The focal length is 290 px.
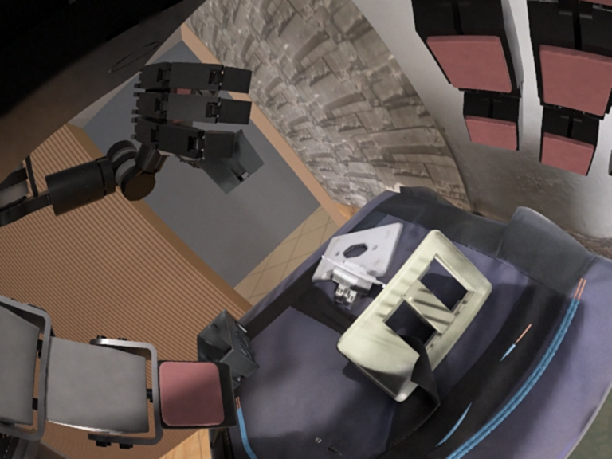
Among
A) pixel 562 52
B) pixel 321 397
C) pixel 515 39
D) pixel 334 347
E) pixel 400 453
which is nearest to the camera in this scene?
pixel 562 52

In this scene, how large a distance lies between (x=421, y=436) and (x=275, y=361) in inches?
7.61

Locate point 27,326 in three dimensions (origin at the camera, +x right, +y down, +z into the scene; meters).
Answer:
(-0.087, 0.030, 0.056)

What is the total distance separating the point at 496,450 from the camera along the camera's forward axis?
10.8cm

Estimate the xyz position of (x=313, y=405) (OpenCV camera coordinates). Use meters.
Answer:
(0.007, 0.158, 0.225)

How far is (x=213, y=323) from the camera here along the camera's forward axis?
14.74 inches

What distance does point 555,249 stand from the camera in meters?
0.17

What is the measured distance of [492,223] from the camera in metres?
0.26

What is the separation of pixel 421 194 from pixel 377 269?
0.482ft

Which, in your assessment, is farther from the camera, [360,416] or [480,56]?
[360,416]

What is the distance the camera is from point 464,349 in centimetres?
17.8

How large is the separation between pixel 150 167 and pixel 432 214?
0.62m

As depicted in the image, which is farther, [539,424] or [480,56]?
[539,424]

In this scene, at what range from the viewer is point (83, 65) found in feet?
0.04

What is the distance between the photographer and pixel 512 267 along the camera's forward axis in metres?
0.19

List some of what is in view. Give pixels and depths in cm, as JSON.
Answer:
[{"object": "cream switch plate", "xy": [385, 361], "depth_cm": 18.3}, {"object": "white socket module", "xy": [356, 277], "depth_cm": 28.0}, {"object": "black outlet box", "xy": [249, 159], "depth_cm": 30.5}]

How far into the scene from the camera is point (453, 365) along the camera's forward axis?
0.17m

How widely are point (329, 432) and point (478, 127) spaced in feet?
0.77
